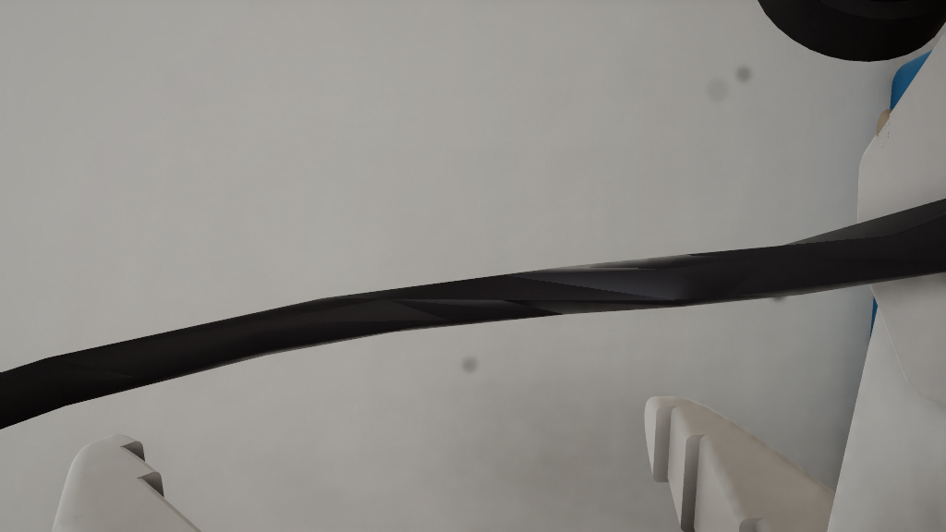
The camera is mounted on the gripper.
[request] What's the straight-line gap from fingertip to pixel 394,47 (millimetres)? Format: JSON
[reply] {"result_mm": 101}
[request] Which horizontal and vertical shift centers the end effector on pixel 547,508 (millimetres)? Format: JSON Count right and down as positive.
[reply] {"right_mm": 8, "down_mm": 61}
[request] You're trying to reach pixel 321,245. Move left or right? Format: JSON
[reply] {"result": "left"}
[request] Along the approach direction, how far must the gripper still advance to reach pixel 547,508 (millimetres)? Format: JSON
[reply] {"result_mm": 67}
